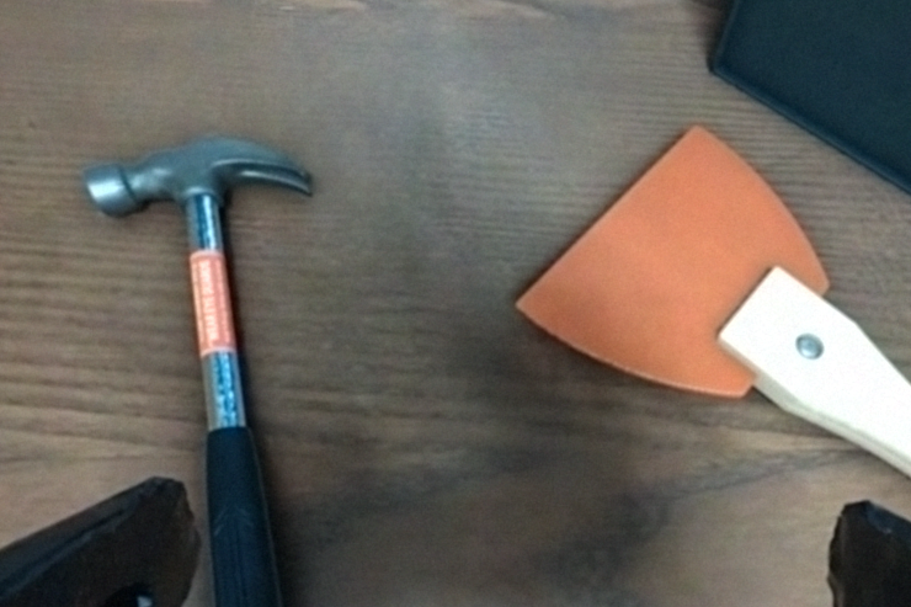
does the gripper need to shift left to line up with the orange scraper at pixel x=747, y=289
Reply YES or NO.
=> NO
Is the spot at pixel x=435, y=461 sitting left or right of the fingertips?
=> left
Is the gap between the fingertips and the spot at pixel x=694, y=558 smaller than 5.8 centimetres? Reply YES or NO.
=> NO
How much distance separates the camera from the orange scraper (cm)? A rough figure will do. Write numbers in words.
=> twenty-one centimetres
